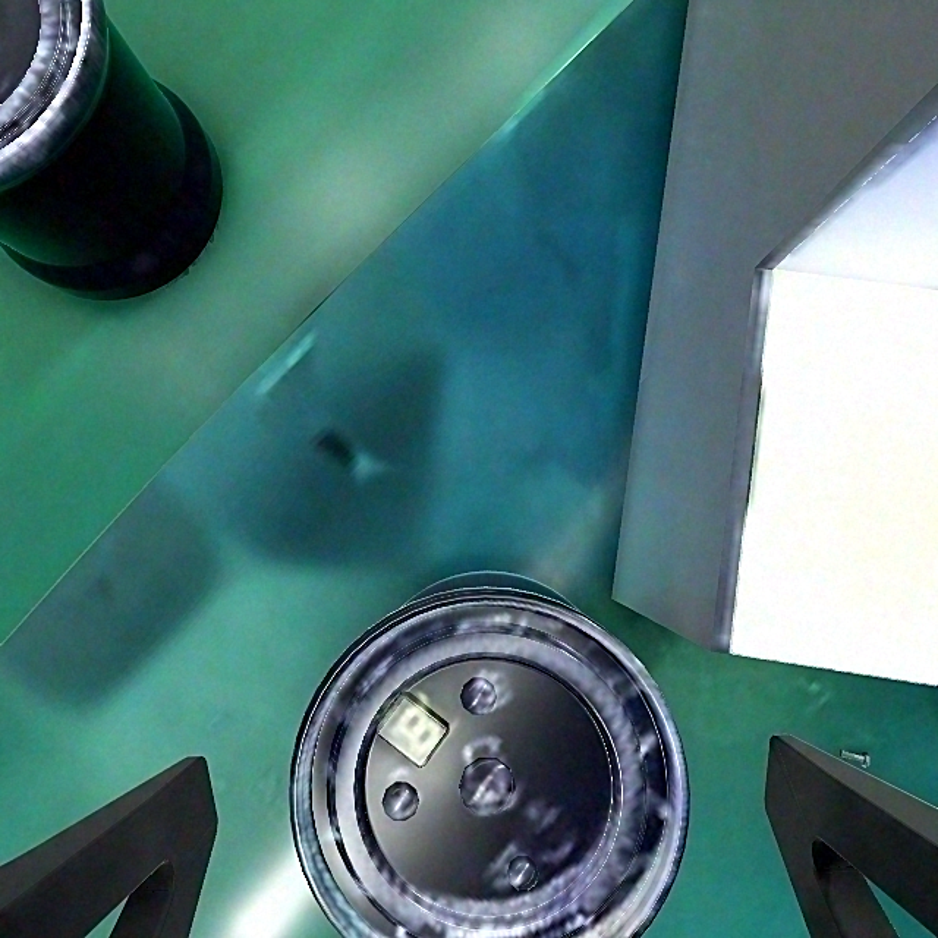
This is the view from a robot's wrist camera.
> How far is the black cylinder at (487, 808) from the end effector fingertips?
0.7in
> What is the depth gap between the gripper fingertips and the surface at (389, 308), along the approach direction only?
4.8in
> To line the hand up with the surface at (138, 103), how far left or right, and how far up or down?
3.4in to the left / 4.6in up
